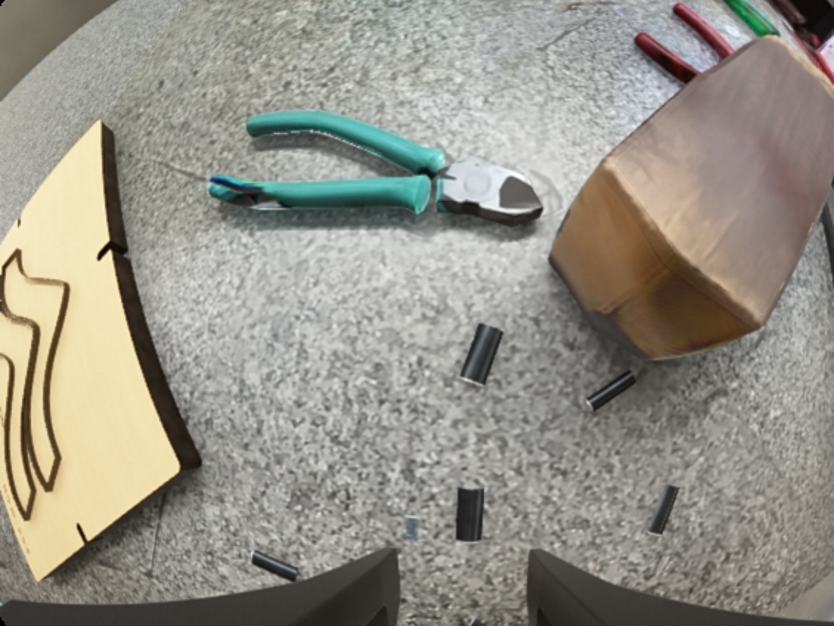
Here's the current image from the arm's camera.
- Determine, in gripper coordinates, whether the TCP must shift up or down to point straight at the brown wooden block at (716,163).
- up
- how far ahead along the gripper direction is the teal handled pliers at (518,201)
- around 8.2 centimeters
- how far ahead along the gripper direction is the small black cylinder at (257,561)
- around 6.1 centimeters
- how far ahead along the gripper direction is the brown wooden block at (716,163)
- around 1.9 centimeters
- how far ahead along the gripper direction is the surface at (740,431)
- around 8.0 centimeters
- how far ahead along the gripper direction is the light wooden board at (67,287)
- around 6.2 centimeters
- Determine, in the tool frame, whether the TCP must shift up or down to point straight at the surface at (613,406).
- up
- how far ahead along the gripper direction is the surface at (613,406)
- around 8.1 centimeters
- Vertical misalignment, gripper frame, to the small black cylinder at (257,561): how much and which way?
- down 5.4 centimeters
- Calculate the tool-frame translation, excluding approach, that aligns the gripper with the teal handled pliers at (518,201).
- right 2.2 centimeters, up 10.7 centimeters
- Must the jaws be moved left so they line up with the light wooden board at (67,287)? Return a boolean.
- true
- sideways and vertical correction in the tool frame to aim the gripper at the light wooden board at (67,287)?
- left 23.6 centimeters, up 7.5 centimeters
